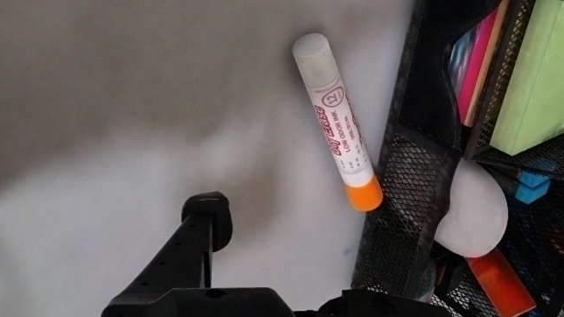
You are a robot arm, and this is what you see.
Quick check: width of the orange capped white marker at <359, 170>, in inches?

approx. 0.6 inches

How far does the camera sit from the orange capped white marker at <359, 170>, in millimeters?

approx. 272 millimeters

